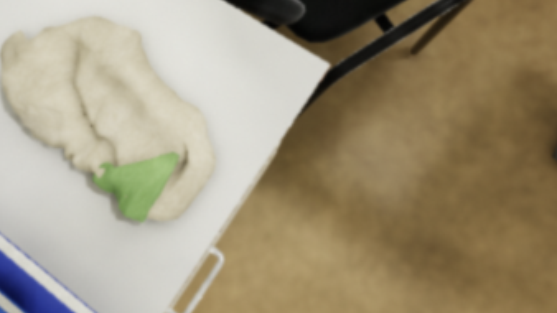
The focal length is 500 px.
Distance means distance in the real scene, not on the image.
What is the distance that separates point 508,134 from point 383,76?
0.273 m

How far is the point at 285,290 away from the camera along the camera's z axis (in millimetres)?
1080

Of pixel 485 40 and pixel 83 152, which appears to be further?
pixel 485 40

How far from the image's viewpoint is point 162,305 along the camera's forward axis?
0.382m

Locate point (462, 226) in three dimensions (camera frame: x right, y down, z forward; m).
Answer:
(0.359, 0.137, 1.116)

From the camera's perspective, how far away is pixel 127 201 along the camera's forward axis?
14.20 inches

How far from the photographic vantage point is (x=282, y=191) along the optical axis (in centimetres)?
110.2

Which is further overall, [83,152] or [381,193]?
[381,193]

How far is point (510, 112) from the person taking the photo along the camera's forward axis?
1.148 metres

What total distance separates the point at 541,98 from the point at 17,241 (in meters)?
1.092

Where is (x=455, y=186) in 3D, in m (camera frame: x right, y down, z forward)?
(0.352, 0.058, 1.125)

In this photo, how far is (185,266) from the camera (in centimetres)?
38.6

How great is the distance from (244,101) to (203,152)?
0.054 metres

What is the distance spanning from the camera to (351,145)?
44.16 inches

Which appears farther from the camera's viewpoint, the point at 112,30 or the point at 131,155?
the point at 112,30

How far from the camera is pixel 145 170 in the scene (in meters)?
0.364

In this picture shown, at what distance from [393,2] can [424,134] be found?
0.477 m
